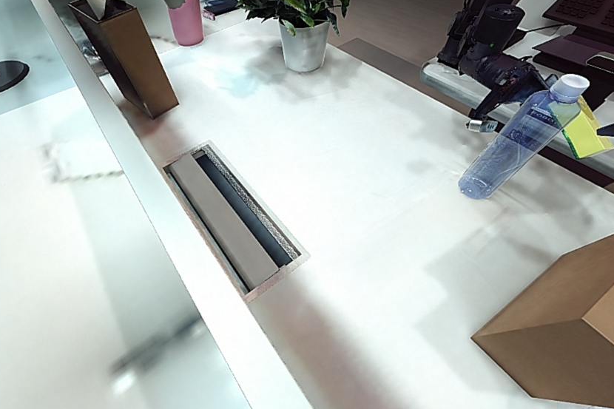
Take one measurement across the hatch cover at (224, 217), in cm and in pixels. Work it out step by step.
Physical size ≈ 6.2 cm
Edge pixels: (209, 228), (234, 211)
Size in the image = √((234 − 209)² + (228 − 211)²) = 30 px
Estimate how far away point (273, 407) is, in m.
0.086
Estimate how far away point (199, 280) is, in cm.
11.1
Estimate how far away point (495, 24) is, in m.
0.458
